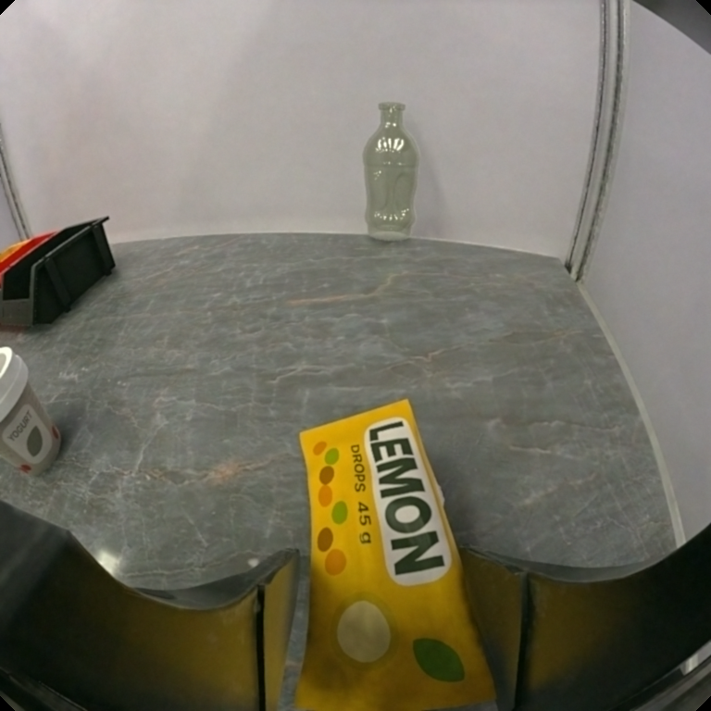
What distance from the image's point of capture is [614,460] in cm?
15.9

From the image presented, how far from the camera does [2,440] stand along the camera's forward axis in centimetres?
12.3

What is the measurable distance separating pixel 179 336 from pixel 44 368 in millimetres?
166

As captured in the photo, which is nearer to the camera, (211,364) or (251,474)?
(251,474)

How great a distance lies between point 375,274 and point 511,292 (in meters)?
0.135

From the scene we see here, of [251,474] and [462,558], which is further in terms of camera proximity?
[251,474]

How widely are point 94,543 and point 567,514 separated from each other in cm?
25.8

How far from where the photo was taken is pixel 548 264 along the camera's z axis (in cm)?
34.9

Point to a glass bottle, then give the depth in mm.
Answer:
(394,162), 322 mm

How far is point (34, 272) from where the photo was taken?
254 millimetres

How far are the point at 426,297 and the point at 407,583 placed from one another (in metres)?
0.246

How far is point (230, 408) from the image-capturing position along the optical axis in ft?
0.675

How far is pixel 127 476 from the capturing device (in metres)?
0.165

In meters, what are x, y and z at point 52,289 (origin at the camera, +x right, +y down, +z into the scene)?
(-0.369, -0.081, 0.291)

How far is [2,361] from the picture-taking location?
13.3 cm

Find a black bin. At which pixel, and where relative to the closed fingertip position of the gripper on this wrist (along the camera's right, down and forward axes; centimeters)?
[48, 291], offset (-38.0, -14.5, 17.7)

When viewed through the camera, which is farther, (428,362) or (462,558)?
(428,362)

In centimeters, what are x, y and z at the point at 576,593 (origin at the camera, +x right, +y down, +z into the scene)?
(4.2, 4.6, 4.4)

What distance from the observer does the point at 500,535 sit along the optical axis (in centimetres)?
13.8

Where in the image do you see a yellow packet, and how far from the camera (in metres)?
(400, 542), 0.095 metres
